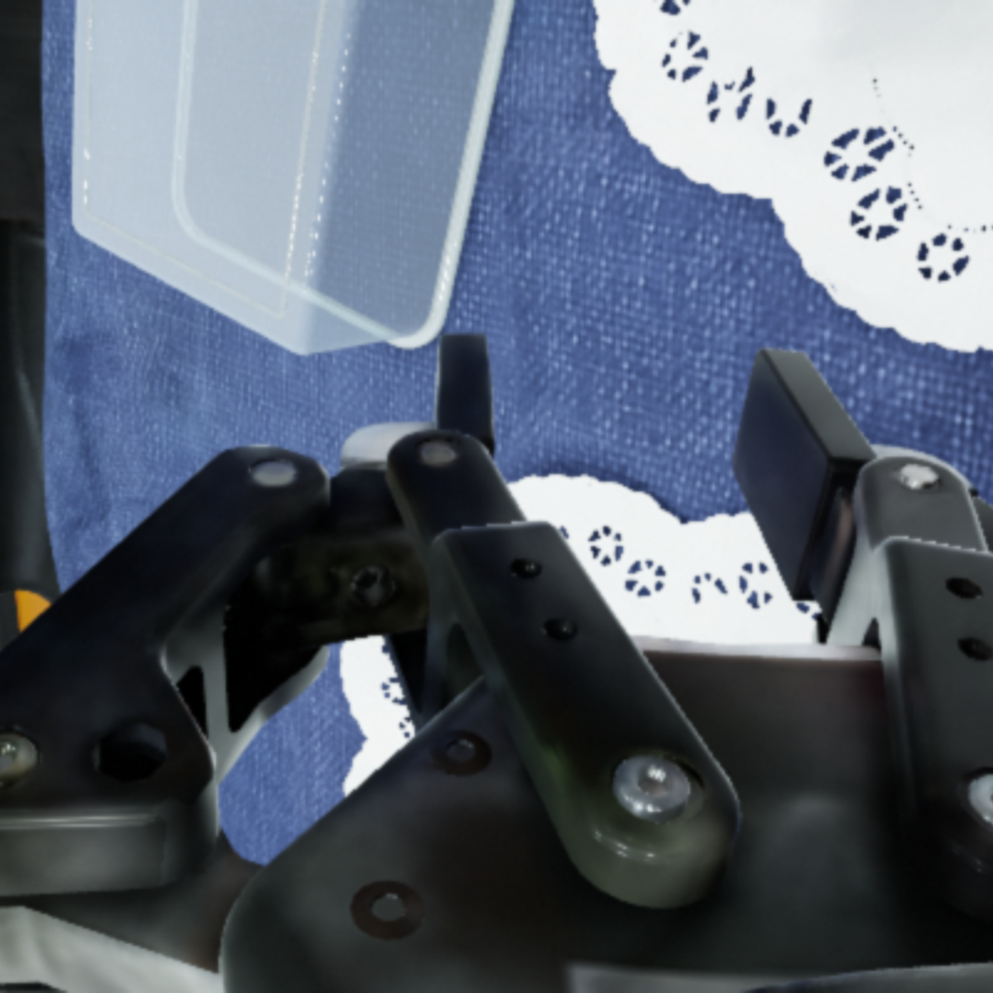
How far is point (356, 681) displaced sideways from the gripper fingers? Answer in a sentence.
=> That's 0.058 m to the left.
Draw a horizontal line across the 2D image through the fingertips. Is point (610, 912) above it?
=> No.
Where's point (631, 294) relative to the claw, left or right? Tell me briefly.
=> My answer: right.
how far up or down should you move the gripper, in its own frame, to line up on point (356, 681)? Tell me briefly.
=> Approximately 0.193 m down.
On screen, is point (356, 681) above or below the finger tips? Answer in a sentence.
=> Point (356, 681) appears below the finger tips in the frame.
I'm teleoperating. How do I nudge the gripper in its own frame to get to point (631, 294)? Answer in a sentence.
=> It's 0.027 m to the right, 0.036 m down and 0.143 m forward.
